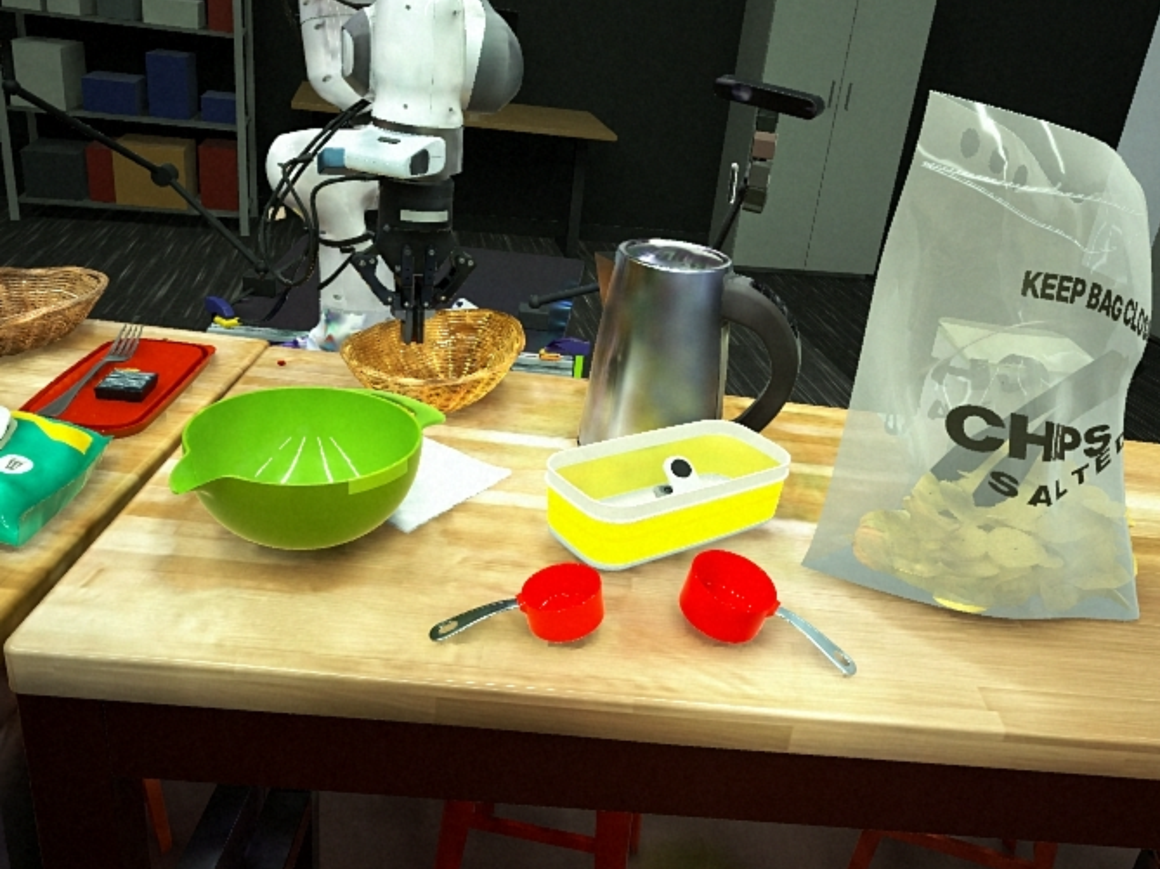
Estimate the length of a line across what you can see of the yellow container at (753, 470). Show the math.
True size ≈ 23.1 cm
Edge pixels: (548, 520), (788, 464)
Size in the image = √((788 − 548)² + (520 − 464)²) = 246 px
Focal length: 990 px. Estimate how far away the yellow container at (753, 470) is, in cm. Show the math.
Distance = focal length × true size ÷ size in the image = 990 × 23.1 ÷ 246 = 93.0 cm
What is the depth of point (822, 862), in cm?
182.4
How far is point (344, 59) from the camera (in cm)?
101.0
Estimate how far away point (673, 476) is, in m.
0.940
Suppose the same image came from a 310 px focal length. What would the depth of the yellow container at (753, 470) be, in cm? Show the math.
Distance = focal length × true size ÷ size in the image = 310 × 23.1 ÷ 246 = 29.1 cm
